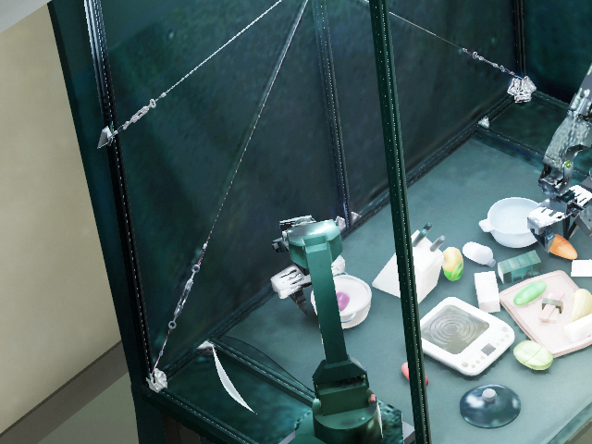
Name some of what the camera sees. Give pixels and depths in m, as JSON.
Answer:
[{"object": "green toy vegetable", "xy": [532, 351], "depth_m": 4.288}, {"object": "white bottle", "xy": [486, 252], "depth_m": 4.511}, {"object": "dark green box", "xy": [509, 271], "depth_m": 4.465}, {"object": "white box", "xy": [484, 278], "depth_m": 4.454}, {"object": "dark dome", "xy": [474, 410], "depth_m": 4.189}, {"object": "white kitchen appliance", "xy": [481, 344], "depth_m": 4.302}]

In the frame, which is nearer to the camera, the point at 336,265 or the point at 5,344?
the point at 336,265

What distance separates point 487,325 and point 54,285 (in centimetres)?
129.3

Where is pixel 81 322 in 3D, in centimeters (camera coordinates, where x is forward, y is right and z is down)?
(533.4, -52.4, 24.6)

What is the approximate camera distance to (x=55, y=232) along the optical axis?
514.0 cm

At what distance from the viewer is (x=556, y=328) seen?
4345 mm

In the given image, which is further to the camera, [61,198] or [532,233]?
[61,198]

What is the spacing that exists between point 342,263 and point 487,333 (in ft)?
1.06

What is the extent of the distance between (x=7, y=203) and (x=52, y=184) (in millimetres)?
135

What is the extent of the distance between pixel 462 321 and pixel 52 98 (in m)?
1.18

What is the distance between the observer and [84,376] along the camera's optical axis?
5.40 metres

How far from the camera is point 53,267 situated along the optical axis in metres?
5.18

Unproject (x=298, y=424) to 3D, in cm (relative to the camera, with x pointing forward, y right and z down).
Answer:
(418.5, 0.4, 38.8)

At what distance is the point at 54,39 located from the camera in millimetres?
4891

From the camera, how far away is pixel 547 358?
4.27 meters

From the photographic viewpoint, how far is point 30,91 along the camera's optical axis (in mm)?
4895

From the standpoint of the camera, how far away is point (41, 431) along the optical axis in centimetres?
535.9
